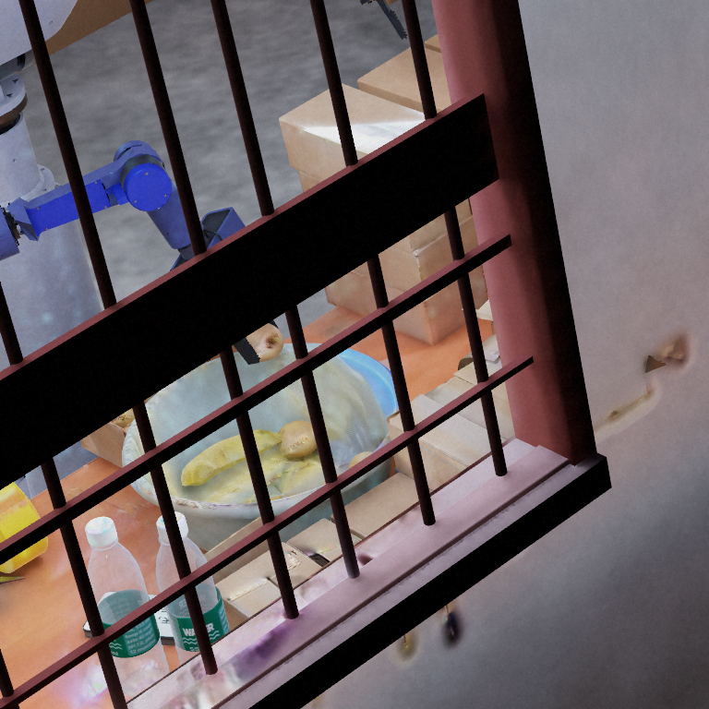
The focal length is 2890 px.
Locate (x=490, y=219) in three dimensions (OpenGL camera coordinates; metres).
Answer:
(0.141, 0.140, -2.996)

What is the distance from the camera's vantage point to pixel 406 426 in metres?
2.986

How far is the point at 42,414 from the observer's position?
2650 mm

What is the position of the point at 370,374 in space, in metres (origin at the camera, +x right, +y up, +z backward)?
(0.020, -0.024, -3.515)

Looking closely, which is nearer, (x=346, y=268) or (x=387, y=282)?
(x=346, y=268)

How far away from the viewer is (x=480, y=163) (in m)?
2.922

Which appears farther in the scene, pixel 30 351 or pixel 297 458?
pixel 30 351

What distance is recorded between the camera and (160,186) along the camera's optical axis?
3315 mm

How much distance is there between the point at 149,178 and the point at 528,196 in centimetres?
56.2

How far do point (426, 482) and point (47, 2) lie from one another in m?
1.012

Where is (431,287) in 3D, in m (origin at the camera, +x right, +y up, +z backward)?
(0.078, 0.068, -2.931)

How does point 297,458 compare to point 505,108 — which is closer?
point 505,108

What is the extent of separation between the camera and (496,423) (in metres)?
3.072

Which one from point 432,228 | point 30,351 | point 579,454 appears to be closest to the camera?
point 579,454

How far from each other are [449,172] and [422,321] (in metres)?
0.828

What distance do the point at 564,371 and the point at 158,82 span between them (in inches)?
25.10

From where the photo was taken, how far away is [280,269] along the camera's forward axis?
2787 mm

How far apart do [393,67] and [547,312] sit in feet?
2.824

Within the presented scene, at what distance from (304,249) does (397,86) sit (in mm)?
975

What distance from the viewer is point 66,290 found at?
400.8 centimetres

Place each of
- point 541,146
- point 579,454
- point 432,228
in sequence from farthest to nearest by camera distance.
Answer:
point 432,228, point 579,454, point 541,146

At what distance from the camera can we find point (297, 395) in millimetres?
3586

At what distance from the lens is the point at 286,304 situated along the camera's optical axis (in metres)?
2.807
